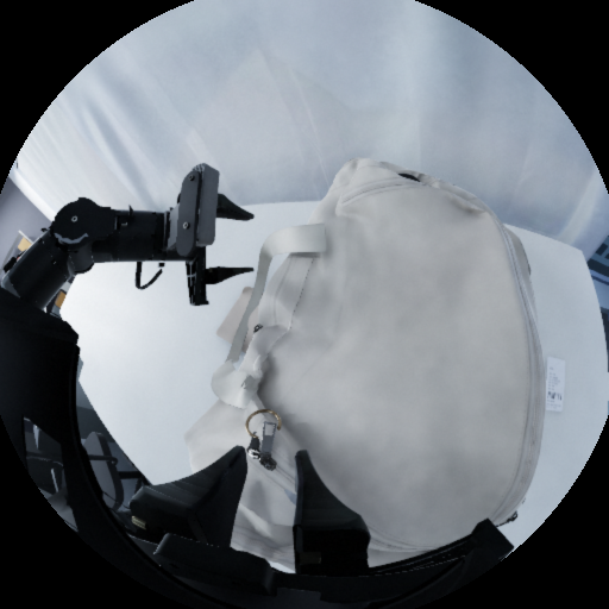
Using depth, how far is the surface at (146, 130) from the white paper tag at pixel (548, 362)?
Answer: about 107.5 centimeters
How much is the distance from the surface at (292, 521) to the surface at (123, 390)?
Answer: about 56.7 centimeters
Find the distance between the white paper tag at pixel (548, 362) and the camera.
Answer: about 19.9 centimeters
